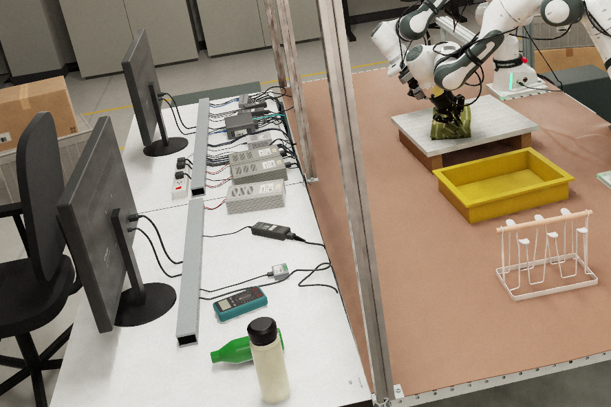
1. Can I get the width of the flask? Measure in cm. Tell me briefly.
That'd be about 7 centimeters.
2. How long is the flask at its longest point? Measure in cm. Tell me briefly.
Around 20 centimeters, longest side.
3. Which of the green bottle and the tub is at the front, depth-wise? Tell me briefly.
the green bottle
